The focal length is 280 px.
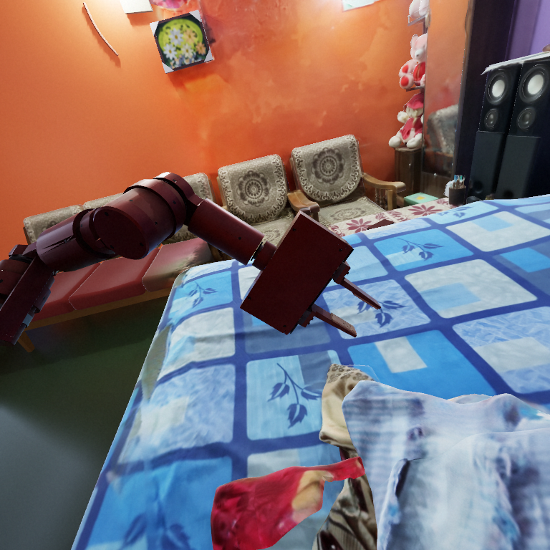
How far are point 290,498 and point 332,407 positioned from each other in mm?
186

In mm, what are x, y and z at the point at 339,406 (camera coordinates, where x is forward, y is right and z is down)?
(509, 119, 243)

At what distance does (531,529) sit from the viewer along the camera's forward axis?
0.216 metres

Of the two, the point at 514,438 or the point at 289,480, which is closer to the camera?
the point at 514,438

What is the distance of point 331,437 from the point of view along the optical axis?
0.447m

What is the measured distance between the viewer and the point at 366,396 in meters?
0.425

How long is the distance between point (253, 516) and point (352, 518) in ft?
0.417

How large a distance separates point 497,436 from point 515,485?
55 millimetres

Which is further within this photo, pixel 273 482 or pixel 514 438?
pixel 273 482

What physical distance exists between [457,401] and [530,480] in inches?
7.23

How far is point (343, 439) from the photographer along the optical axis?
17.21 inches

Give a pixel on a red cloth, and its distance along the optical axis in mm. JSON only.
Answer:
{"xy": [262, 510], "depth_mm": 352}

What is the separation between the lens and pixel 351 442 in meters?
0.428

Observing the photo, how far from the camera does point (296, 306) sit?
0.350 meters

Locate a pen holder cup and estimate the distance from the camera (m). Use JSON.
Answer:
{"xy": [457, 199], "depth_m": 1.530}

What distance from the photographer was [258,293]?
1.139ft

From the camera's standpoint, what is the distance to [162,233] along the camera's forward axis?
0.287 metres

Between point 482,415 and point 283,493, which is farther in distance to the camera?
point 283,493

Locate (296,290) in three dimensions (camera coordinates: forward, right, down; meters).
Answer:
(0.342, 0.026, 0.019)
